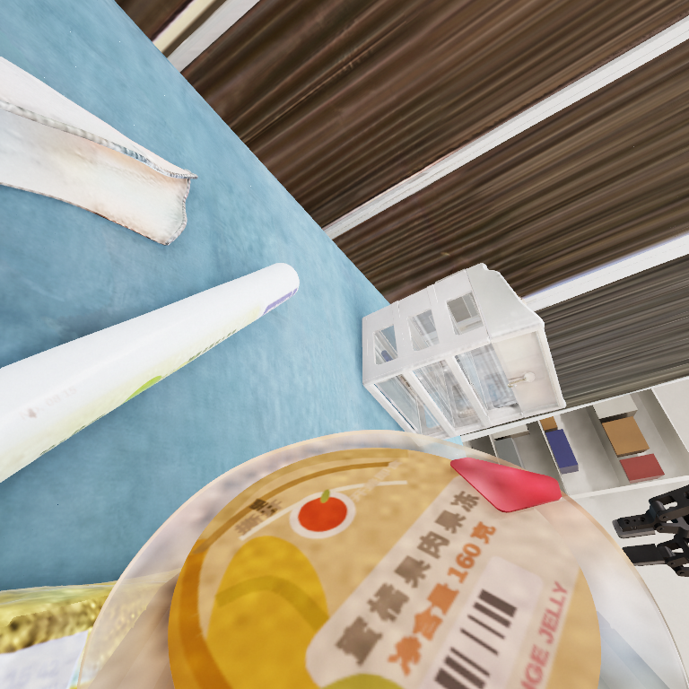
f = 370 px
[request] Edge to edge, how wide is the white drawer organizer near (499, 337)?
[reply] The white drawer organizer near (499, 337) is roughly 9.7 in across.
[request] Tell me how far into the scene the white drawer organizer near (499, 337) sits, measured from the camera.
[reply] The white drawer organizer near (499, 337) lies at roughly 18.1 in from the camera.
